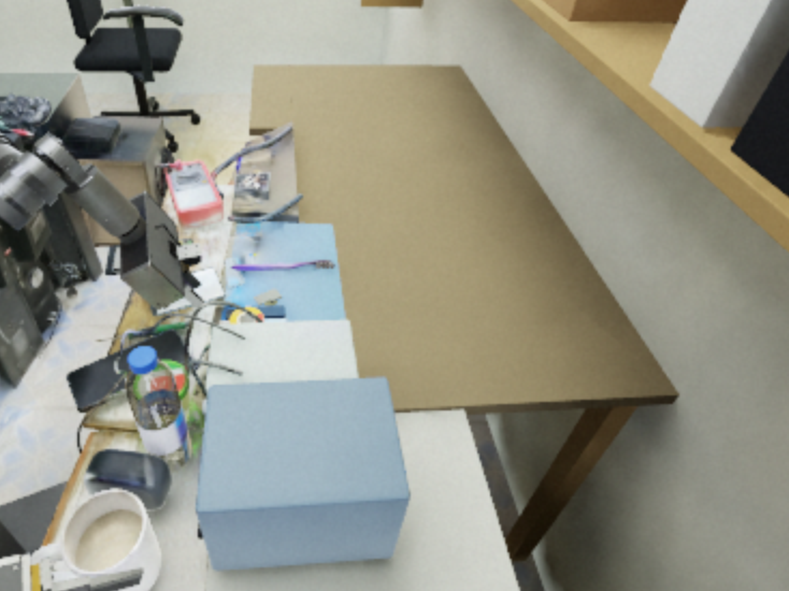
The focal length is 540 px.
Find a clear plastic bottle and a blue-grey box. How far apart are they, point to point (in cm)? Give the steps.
Clear plastic bottle: at (151, 415), depth ≈ 58.8 cm
Blue-grey box: at (276, 448), depth ≈ 54.7 cm
Gap in the image plane ≈ 14.2 cm
Depth gap = 58.8 − 54.7 = 4.1 cm
Distance = √(gap in the image plane² + depth gap²) = √(14.2² + 4.1²) = 14.8 cm
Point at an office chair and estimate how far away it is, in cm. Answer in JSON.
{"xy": [132, 46], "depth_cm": 238.4}
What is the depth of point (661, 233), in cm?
81.6
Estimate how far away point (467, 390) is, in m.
0.778
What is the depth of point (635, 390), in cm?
78.9
